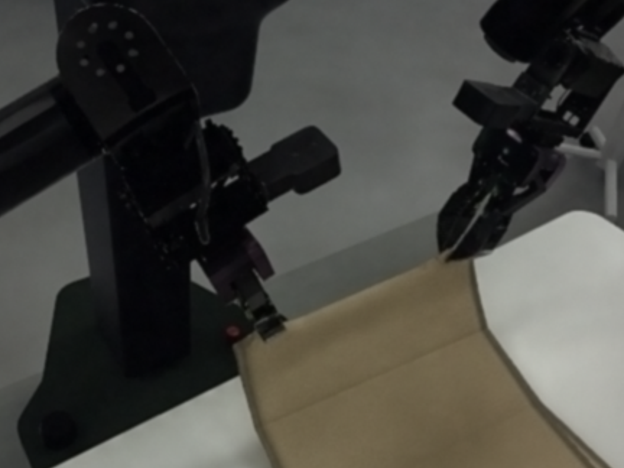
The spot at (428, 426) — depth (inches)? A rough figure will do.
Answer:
~33 inches
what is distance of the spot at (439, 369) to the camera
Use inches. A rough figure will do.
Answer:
~35 inches
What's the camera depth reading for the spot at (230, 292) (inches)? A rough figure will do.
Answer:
~25 inches
